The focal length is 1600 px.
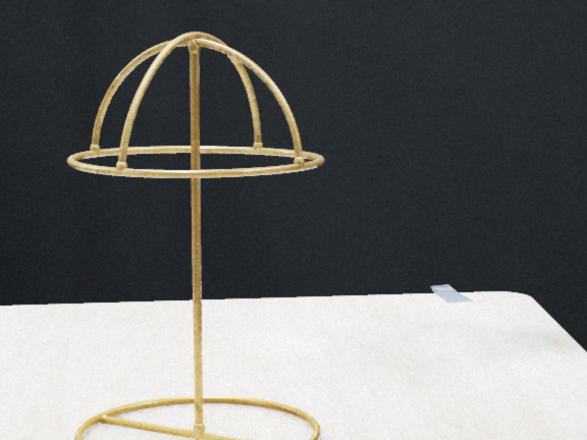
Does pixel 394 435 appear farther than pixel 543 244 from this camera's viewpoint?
No

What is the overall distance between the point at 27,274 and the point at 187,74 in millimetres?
378

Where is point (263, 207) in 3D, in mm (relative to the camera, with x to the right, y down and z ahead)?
(-45, -19, 2404)

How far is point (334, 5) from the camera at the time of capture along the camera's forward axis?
2372 millimetres

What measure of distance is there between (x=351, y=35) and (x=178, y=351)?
121.8 cm

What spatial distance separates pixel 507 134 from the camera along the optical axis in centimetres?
242.1

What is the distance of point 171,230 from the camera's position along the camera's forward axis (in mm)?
2406

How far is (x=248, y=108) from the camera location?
2372 millimetres

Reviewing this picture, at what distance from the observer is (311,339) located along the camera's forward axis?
1.267m

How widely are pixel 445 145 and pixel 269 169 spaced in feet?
4.907

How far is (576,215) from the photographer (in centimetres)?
243.9

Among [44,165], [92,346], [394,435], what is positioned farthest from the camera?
[44,165]

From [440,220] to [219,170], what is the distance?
153.0 cm

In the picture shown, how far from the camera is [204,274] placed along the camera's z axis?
2415mm

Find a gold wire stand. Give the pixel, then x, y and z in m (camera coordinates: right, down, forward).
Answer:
(108, 416), at (-0.122, 0.130, 1.055)

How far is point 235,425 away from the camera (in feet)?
3.435

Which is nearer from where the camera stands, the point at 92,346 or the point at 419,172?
the point at 92,346

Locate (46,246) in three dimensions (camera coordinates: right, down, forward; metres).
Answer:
(-0.366, 0.040, 2.367)
